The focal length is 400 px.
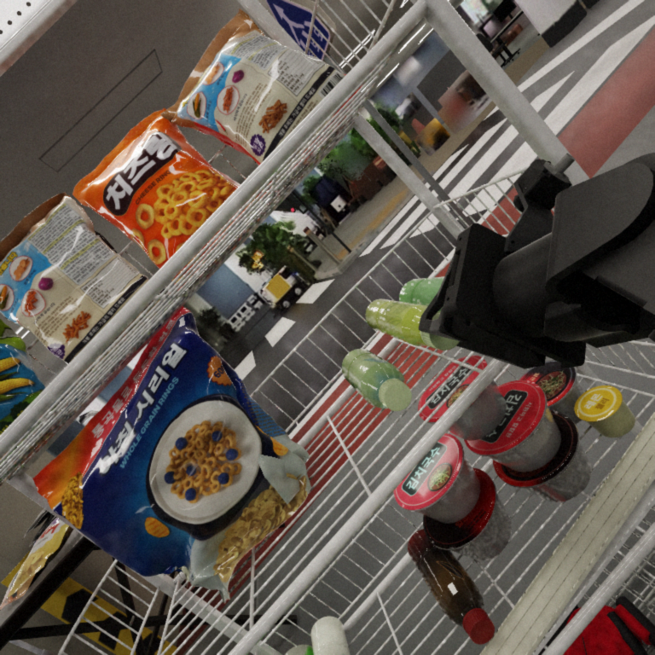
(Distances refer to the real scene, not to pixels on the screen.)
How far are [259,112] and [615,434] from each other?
598 mm

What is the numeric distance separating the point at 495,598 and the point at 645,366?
26.61 inches

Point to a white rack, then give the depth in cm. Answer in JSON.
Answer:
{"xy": [65, 383], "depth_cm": 31.0}

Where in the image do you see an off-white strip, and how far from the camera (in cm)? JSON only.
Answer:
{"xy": [536, 624], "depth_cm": 44.0}

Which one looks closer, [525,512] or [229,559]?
[229,559]

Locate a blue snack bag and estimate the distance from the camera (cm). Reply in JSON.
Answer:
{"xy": [197, 458], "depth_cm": 44.8}

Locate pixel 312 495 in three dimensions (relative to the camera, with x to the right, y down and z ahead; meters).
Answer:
(-0.069, 0.782, 1.864)

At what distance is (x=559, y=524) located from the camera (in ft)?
2.947

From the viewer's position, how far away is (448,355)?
1840 mm

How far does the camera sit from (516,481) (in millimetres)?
518

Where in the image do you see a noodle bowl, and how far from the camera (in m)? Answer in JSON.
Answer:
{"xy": [529, 420], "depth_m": 0.483}

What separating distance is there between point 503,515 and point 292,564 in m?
1.312

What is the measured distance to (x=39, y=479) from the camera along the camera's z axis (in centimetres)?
51.3

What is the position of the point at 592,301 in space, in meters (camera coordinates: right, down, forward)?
(0.135, -0.013, 0.205)

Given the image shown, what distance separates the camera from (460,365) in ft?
1.387

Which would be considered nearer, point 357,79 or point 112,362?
point 357,79

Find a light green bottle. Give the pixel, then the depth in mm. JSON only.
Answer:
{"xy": [403, 322], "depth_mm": 378}

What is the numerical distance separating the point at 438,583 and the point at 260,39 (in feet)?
2.316

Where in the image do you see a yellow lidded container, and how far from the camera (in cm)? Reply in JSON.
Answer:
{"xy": [608, 405], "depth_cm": 51.8}

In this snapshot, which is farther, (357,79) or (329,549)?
(329,549)

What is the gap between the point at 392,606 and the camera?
1082mm

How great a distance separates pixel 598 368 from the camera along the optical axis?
1.130m

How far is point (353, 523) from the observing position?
0.362m
